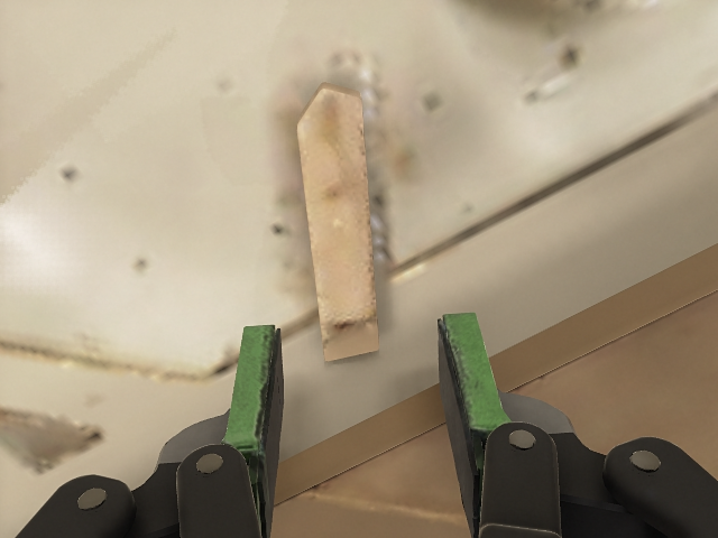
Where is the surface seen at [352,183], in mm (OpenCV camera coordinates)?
(-2, -24, 191)

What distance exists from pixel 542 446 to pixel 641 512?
18mm

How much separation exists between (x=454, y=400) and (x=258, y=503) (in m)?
0.041

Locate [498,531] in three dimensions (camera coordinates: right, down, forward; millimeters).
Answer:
(20, 37, 98)

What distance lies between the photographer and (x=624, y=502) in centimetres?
10.9

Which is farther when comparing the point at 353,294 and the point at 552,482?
the point at 353,294

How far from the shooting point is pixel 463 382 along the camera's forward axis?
0.445ft

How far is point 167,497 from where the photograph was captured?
4.69 inches

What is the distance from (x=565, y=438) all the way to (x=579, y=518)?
0.58 inches

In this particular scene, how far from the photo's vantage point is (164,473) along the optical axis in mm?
124

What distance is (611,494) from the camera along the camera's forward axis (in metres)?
0.112

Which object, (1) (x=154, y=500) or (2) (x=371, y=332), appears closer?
(1) (x=154, y=500)

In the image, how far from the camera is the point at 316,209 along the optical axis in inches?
7.65

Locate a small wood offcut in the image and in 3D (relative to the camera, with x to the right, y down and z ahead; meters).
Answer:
[348, 289], at (-0.003, 0.006, 0.207)

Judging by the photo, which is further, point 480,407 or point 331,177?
point 331,177

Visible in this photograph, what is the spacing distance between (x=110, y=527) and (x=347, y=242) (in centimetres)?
10.9

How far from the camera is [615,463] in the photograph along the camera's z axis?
112 millimetres

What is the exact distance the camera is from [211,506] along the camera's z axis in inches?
4.32
